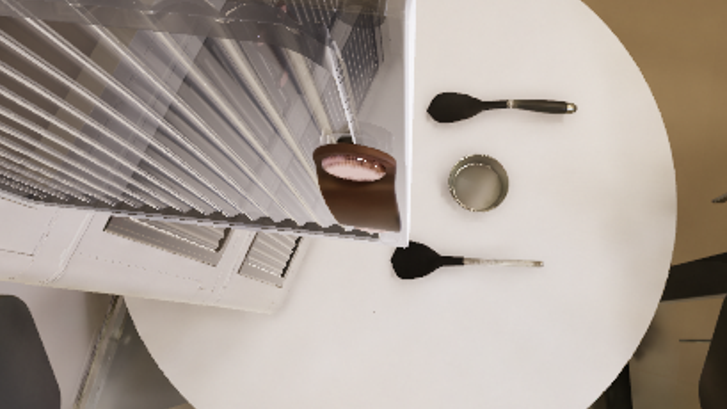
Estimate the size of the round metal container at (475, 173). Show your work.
True span ≈ 9.5 cm
Edge pixels: (447, 184), (507, 184)
Span in the image = 507 − 447 = 60 px
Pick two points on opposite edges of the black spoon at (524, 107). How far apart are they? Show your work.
True span ≈ 23.7 cm
Edge pixels: (428, 107), (577, 107)
Span in the image = 577 − 428 = 149 px
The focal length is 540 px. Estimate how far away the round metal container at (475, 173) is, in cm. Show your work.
Distance = focal length × true span ÷ span in the image = 540 × 9.5 ÷ 60 = 85.5 cm
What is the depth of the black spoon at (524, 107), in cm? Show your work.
Distance = focal length × true span ÷ span in the image = 540 × 23.7 ÷ 149 = 85.9 cm
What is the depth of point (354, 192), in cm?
14.3
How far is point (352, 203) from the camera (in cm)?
14.8
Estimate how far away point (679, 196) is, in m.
1.605
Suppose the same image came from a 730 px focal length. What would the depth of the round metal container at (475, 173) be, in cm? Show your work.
Distance = focal length × true span ÷ span in the image = 730 × 9.5 ÷ 60 = 115.6 cm
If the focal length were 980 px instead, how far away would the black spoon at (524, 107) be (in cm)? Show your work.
Distance = focal length × true span ÷ span in the image = 980 × 23.7 ÷ 149 = 155.9 cm
